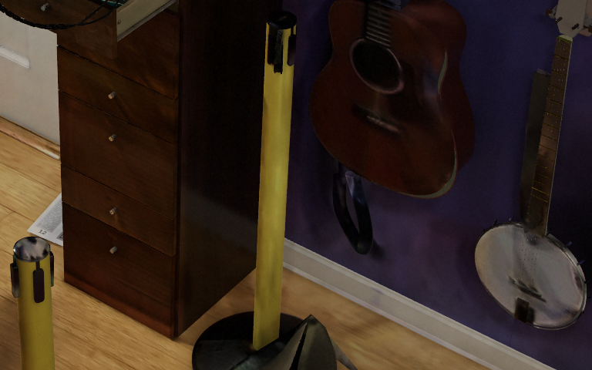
> Guess how far the yellow cylinder seen at (277, 107) is from the lens. Use cm. Don't use digits.
Four hundred centimetres
> For this image, determine the depth of the point at (237, 268). Use cm. Don't use digits.
Four hundred seventy-two centimetres
> How far off is the point at (523, 58) from whoever took this picture, in cm? Don't use digits.
Four hundred two centimetres
